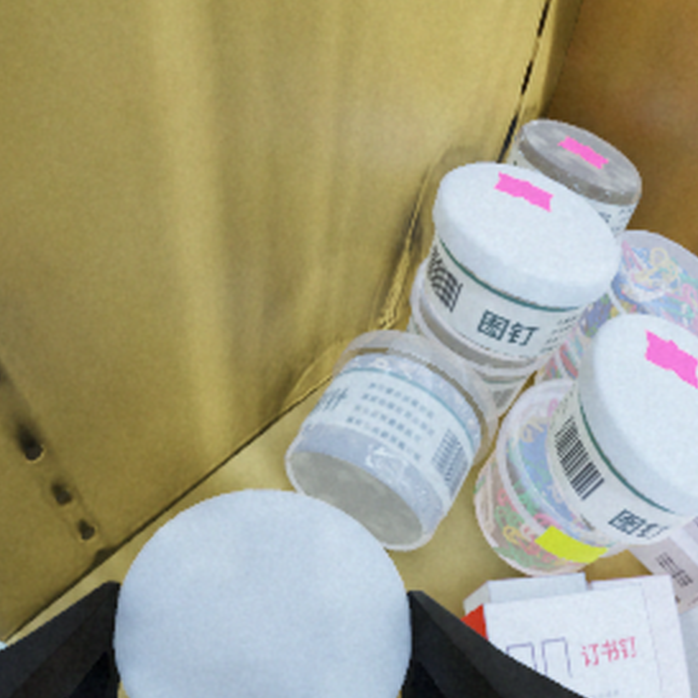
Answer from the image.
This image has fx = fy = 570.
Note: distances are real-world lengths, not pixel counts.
Going straight from the spot at pixel (441, 216) to the spot at pixel (520, 236) covers 2.3cm.
Going straight from the spot at pixel (540, 694) to the spot at pixel (584, 512) covers 9.0cm.
Going straight from the spot at pixel (586, 689) to the spot at pixel (175, 599) covers 10.4cm.
Comparing how far the spot at pixel (540, 694) and the spot at pixel (441, 216) are from the camera, the farther is the spot at pixel (441, 216).
For the spot at pixel (80, 660) versus the spot at pixel (584, 512), closer to the camera is the spot at pixel (80, 660).
